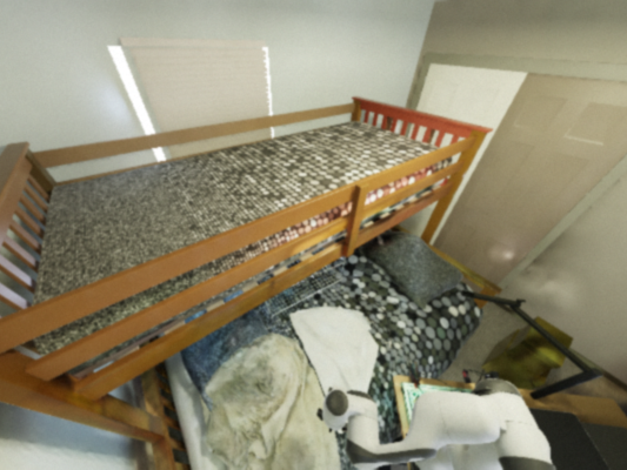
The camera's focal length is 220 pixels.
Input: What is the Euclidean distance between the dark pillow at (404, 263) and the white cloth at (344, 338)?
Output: about 0.75 m
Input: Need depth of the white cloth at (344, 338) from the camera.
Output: about 1.42 m
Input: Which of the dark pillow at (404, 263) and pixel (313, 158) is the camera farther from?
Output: the dark pillow at (404, 263)
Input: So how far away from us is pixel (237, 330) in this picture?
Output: about 1.27 m
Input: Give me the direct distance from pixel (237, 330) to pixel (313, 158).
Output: about 1.10 m
